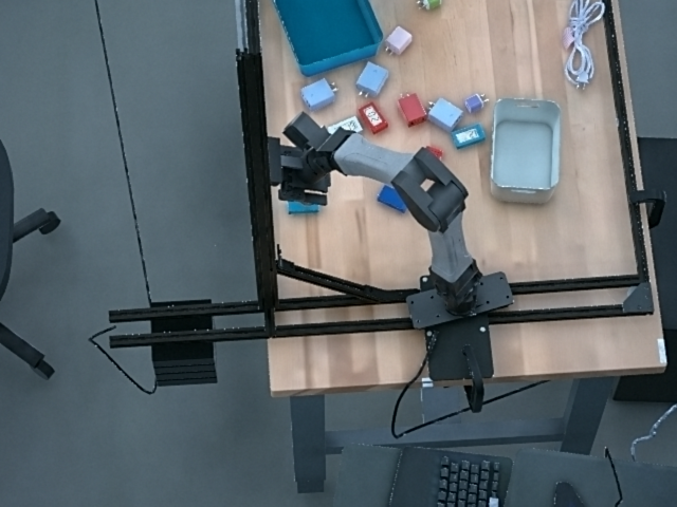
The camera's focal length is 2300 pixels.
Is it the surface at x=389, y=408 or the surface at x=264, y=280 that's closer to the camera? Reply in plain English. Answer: From the camera's viewpoint, the closer of the surface at x=389, y=408 and the surface at x=264, y=280 is the surface at x=264, y=280.
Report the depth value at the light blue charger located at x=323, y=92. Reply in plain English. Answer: As far as I can tell, the light blue charger located at x=323, y=92 is 4.61 m from the camera.
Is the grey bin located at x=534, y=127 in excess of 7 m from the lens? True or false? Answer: False
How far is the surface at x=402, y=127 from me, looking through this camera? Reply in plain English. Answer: The surface at x=402, y=127 appears at a camera distance of 4.62 m.
